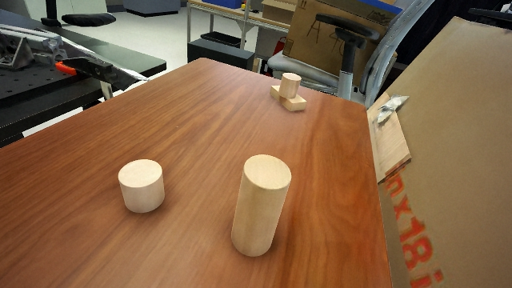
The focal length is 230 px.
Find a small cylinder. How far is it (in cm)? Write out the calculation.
Position in the image: (139, 196)
Endpoints: (136, 160), (149, 211)
Size in pixels = √((149 − 136)² + (211 − 160)²) = 53 px
True size ≈ 4.0 cm
Distance from the camera = focal length × true size ÷ size in pixels = 230 × 4.0 ÷ 53 = 17.4 cm
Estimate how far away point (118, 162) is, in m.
0.21
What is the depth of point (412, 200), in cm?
22.2
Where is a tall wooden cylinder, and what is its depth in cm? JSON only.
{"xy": [264, 184], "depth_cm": 13.7}
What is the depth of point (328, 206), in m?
0.21
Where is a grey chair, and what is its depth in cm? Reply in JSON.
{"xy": [316, 78], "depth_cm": 109.7}
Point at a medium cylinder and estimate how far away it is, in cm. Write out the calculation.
Position in the image: (286, 88)
Endpoints: (286, 98), (292, 73)
Size in pixels = √((292 − 286)² + (98 − 73)²) = 26 px
True size ≈ 3.8 cm
Distance from the camera = focal length × true size ÷ size in pixels = 230 × 3.8 ÷ 26 = 33.6 cm
